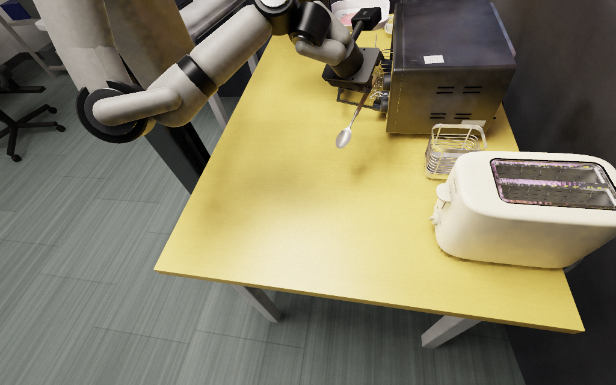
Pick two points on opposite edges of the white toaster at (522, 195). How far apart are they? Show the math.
Physical size ~ 19.6 cm
Opposite edges: (520, 265), (524, 152)
Size in pixels = sqrt((524 - 520)**2 + (265 - 152)**2) = 113 px
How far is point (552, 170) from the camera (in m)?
0.44
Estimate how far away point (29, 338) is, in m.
1.29
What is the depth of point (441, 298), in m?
0.49
